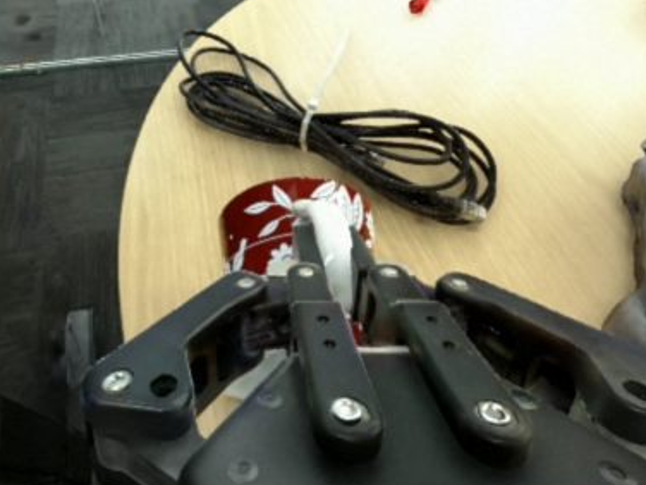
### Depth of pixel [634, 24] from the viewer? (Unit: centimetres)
Approximately 56 cm.

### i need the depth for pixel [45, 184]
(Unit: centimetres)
Roughly 113 cm.

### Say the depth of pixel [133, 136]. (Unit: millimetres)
1286 mm from the camera.

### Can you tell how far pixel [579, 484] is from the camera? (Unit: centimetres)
About 8 cm from the camera.

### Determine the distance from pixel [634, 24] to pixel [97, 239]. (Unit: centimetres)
My estimate is 114 cm.

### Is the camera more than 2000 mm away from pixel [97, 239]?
no

